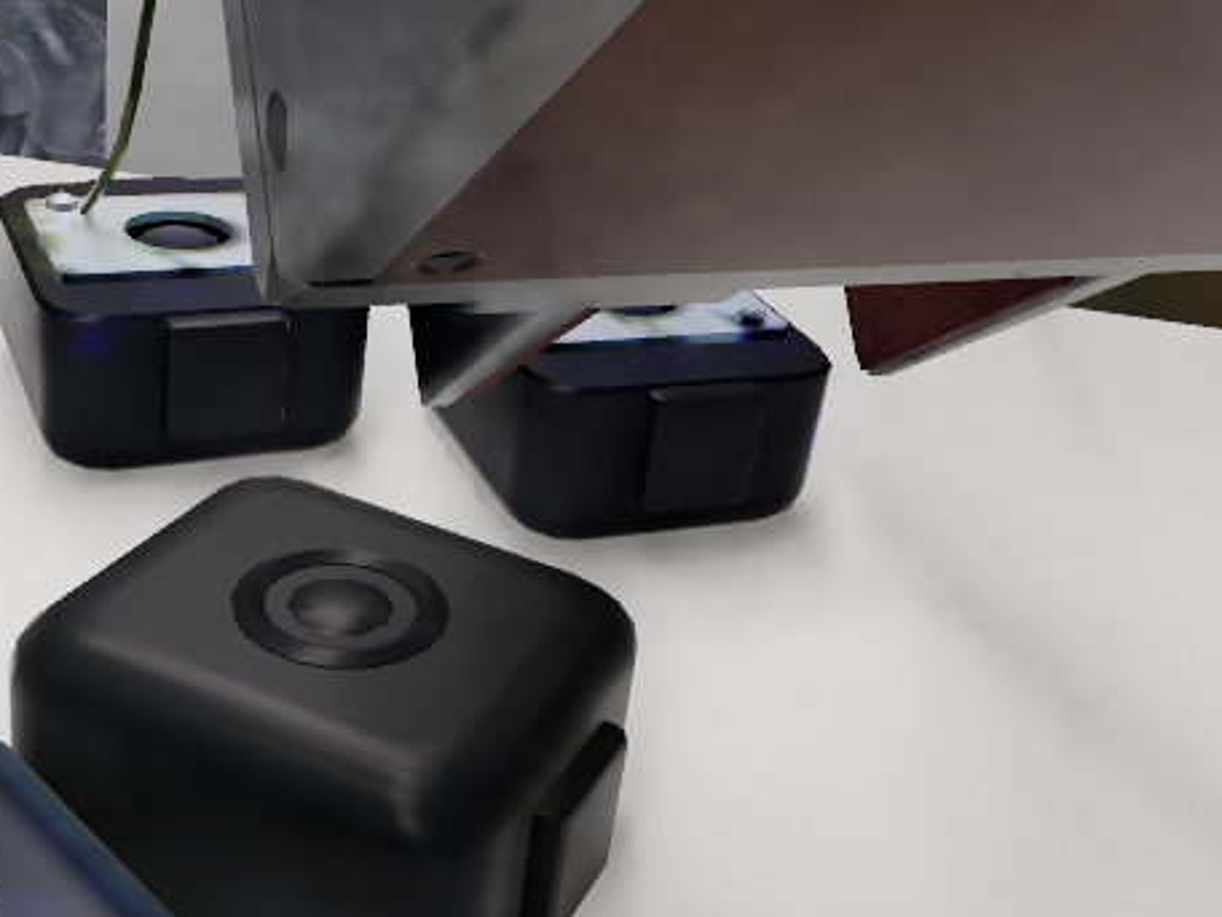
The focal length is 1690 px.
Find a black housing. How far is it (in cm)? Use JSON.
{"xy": [446, 706], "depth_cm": 15.1}
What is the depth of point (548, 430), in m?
0.217
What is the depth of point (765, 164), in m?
0.095
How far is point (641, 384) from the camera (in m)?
0.217
